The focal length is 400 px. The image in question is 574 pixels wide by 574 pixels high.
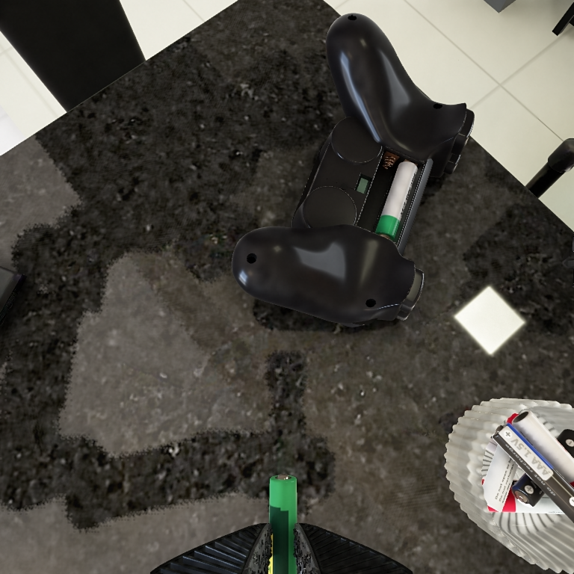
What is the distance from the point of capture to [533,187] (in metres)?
0.41

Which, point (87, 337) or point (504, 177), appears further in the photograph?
point (504, 177)

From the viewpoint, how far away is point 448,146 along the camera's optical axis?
209mm

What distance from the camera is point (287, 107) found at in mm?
261

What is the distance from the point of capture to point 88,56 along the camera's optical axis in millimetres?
565

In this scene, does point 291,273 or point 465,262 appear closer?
point 291,273

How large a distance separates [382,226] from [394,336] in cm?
6.3

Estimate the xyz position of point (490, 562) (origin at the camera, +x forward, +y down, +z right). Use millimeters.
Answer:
(199, 136, 101)

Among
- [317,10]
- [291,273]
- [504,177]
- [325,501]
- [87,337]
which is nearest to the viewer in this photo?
[291,273]

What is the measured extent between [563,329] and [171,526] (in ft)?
0.77

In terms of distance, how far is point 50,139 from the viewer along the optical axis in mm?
256

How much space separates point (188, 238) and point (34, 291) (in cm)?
9.3

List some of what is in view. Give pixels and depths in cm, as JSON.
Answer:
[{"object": "black game controller", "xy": [282, 265], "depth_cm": 17.1}]

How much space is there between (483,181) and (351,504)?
20.1 centimetres

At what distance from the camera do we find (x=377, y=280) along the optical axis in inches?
7.74

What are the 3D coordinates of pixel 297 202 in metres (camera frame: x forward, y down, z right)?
(0.245, -0.052, 0.006)

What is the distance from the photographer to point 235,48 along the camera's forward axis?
0.892 ft

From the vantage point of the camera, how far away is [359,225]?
216 mm
